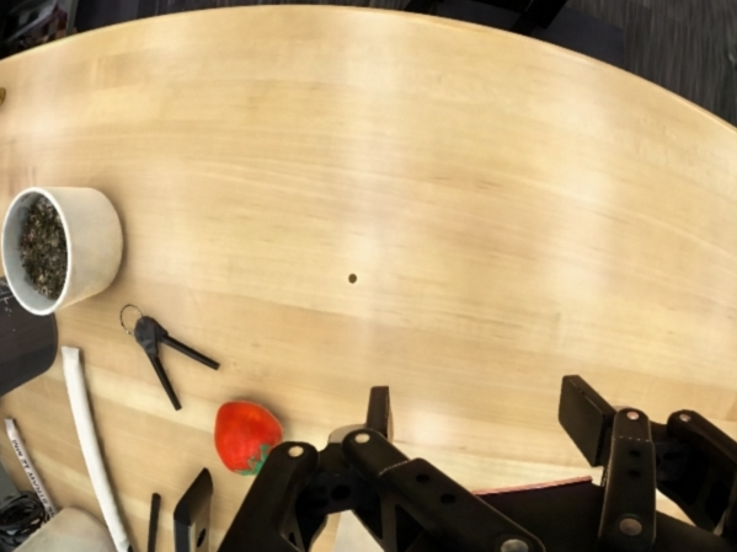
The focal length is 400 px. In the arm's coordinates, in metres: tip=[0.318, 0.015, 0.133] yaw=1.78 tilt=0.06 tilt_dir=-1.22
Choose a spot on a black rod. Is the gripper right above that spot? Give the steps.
Black rod: at (151, 542)
Where the gripper would land: (457, 340)
Gap right in the image ≈ -0.277 m
Gap up in the image ≈ -0.200 m
Image right, in the arm's axes = (cos(yaw), sin(yaw)) = (cos(1.78), sin(1.78)) = (-0.208, 0.978)
Image up, in the arm's axes = (-sin(yaw), cos(yaw)) = (-0.978, -0.208)
Move = gap right * image right + gap up * image up = -0.277 * (-0.208, 0.978) + (-0.200) * (-0.978, -0.208) = (0.253, -0.229) m
Goal = tip + move = (0.318, 0.015) + (0.253, -0.229) = (0.571, -0.214) m
Length of the move = sqrt(0.253^2 + (-0.229)^2) = 0.341 m
Lined up (within 0.02 m)? 0.341 >= 0.02, so no
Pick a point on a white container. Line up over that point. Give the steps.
White container: at (49, 240)
Where the gripper would land: (457, 340)
Gap right in the image ≈ -0.247 m
Gap up in the image ≈ 0.085 m
Image right, in the arm's axes = (cos(yaw), sin(yaw)) = (cos(1.78), sin(1.78)) = (-0.208, 0.978)
Image up, in the arm's axes = (-sin(yaw), cos(yaw)) = (-0.978, -0.208)
Move = gap right * image right + gap up * image up = -0.247 * (-0.208, 0.978) + 0.085 * (-0.978, -0.208) = (-0.032, -0.259) m
Goal = tip + move = (0.318, 0.015) + (-0.032, -0.259) = (0.286, -0.244) m
Length of the move = sqrt((-0.032)^2 + (-0.259)^2) = 0.261 m
Lined up to begin with (within 0.02 m)? 0.261 >= 0.02, so no
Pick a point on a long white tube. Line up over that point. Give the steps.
Long white tube: at (68, 358)
Where the gripper would land: (457, 340)
Gap right in the image ≈ -0.294 m
Gap up in the image ≈ -0.007 m
Image right, in the arm's axes = (cos(yaw), sin(yaw)) = (cos(1.78), sin(1.78)) = (-0.208, 0.978)
Image up, in the arm's axes = (-sin(yaw), cos(yaw)) = (-0.978, -0.208)
Move = gap right * image right + gap up * image up = -0.294 * (-0.208, 0.978) + (-0.007) * (-0.978, -0.208) = (0.068, -0.286) m
Goal = tip + move = (0.318, 0.015) + (0.068, -0.286) = (0.386, -0.271) m
Length of the move = sqrt(0.068^2 + (-0.286)^2) = 0.294 m
Lined up to begin with (within 0.02 m)? 0.294 >= 0.02, so no
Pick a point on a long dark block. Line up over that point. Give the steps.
Long dark block: at (190, 545)
Where the gripper would land: (457, 340)
Gap right in the image ≈ -0.194 m
Gap up in the image ≈ -0.147 m
Image right, in the arm's axes = (cos(yaw), sin(yaw)) = (cos(1.78), sin(1.78)) = (-0.208, 0.978)
Image up, in the arm's axes = (-sin(yaw), cos(yaw)) = (-0.978, -0.208)
Move = gap right * image right + gap up * image up = -0.194 * (-0.208, 0.978) + (-0.147) * (-0.978, -0.208) = (0.184, -0.159) m
Goal = tip + move = (0.318, 0.015) + (0.184, -0.159) = (0.502, -0.144) m
Length of the move = sqrt(0.184^2 + (-0.159)^2) = 0.243 m
Lined up to begin with (within 0.02 m)? 0.243 >= 0.02, so no
